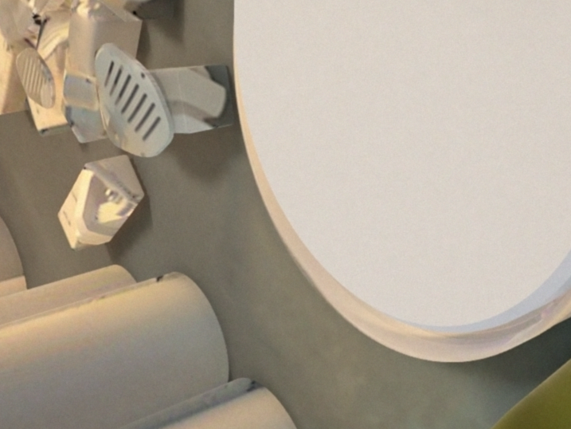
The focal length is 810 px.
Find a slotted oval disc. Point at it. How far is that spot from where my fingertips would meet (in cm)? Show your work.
Where the fingertips would meet: at (354, 298), depth ≈ 9.5 cm
Slotted oval disc: at (142, 102), depth ≈ 39.8 cm
Forward = object depth - fingertip depth = 39.8 - 9.5 = 30.3 cm
Right of the fingertips ≈ -10.0 cm
Down from the fingertips ≈ -8.2 cm
Total distance = √(forward² + right² + down²) = √(30.3² + (-10.0)² + (-8.2)²) = 32.9 cm
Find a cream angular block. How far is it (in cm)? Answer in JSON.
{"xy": [95, 217], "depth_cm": 50.2}
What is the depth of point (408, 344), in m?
0.30
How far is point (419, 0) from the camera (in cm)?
22.8
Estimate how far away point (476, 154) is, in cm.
22.7
